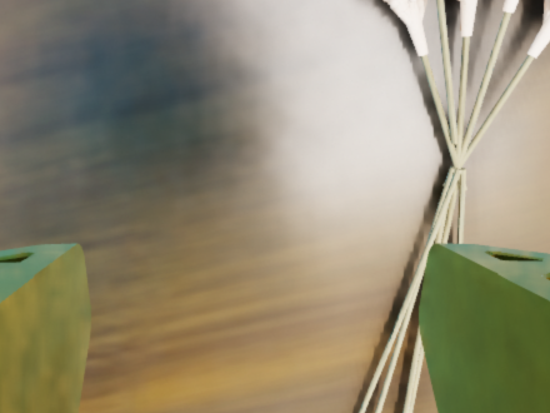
Find the distance between the spot at pixel column 453, row 250 and the camera. Give it in cm. Answer in a sentence. Answer: The spot at pixel column 453, row 250 appears at a camera distance of 7.6 centimeters.
Find the distance between the spot at pixel column 406, row 117 and the camera. Give it in cm. Answer in a sentence. Answer: The spot at pixel column 406, row 117 appears at a camera distance of 20.5 centimeters.
Find the distance between the spot at pixel column 390, row 30 and the camera. Give it in cm. Answer in a sentence. Answer: The spot at pixel column 390, row 30 appears at a camera distance of 19.6 centimeters.
Find the distance between the spot at pixel column 336, row 135 and the camera. Give it in cm. Answer in a sentence. Answer: The spot at pixel column 336, row 135 appears at a camera distance of 20.5 centimeters.
